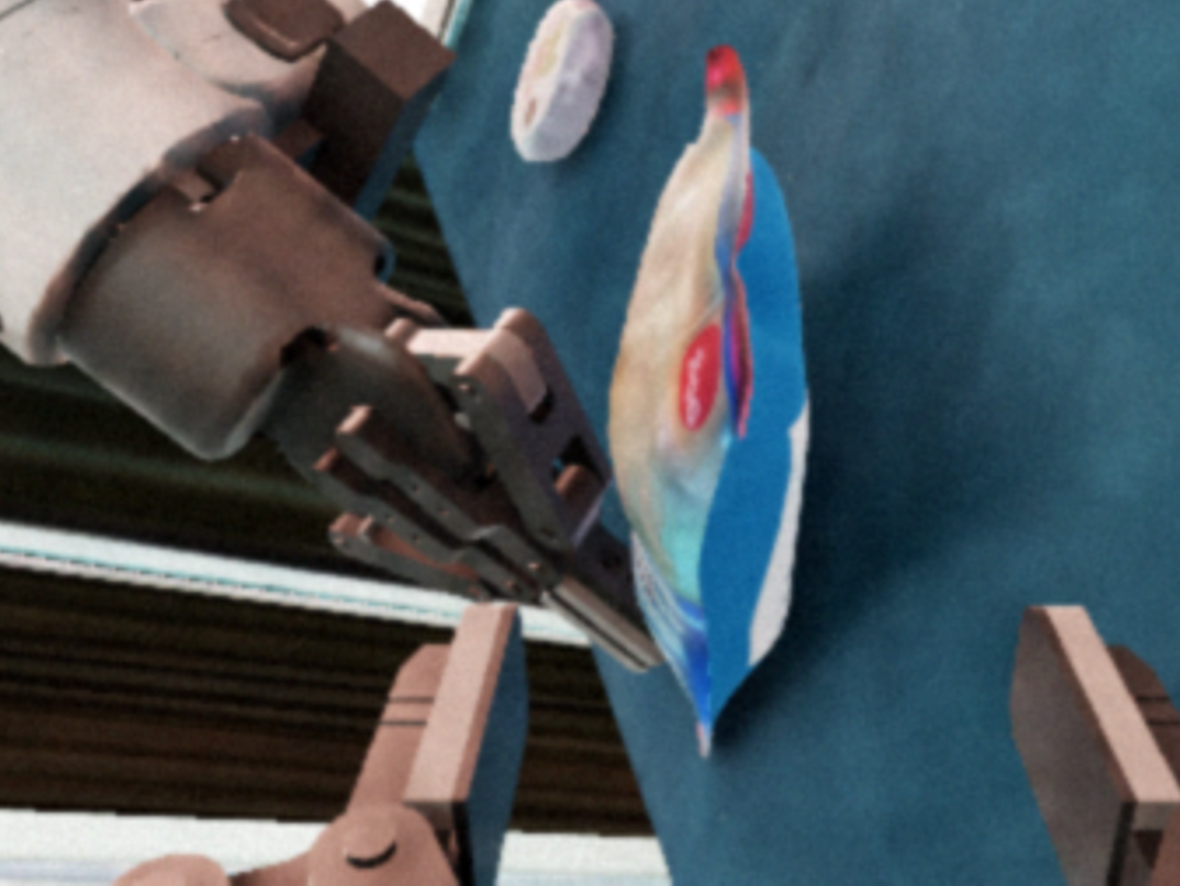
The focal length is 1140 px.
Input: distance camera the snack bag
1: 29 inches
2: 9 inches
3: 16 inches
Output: 2: 9 inches
